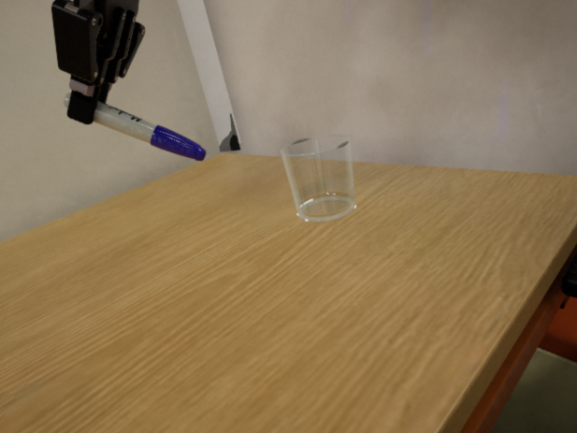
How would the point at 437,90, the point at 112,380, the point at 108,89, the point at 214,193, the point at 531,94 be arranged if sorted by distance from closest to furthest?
the point at 112,380 < the point at 108,89 < the point at 531,94 < the point at 437,90 < the point at 214,193

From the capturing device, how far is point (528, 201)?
40.3cm

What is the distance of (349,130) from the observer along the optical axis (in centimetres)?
72.5

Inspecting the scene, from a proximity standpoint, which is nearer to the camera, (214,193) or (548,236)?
(548,236)

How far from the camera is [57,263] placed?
20.81 inches

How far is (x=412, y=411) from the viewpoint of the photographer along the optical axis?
216 millimetres

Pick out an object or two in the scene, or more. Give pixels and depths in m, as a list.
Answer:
- marker [162,136]: 0.370 m
- glass cup [332,172]: 0.428 m

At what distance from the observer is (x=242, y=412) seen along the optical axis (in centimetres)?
24.0

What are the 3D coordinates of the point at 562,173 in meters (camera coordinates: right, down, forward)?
(0.354, -0.056, 0.503)

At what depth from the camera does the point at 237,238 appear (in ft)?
1.557

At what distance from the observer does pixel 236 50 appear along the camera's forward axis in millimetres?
857

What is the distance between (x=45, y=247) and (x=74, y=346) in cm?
32.1

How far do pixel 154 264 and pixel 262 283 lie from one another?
6.32 inches

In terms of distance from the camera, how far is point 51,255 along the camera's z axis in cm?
55.9

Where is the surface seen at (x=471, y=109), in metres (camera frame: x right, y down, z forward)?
(0.259, -0.151, 0.551)

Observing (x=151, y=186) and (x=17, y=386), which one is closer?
(x=17, y=386)

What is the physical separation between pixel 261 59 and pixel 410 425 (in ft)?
2.481

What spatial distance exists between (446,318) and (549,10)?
1.297 feet
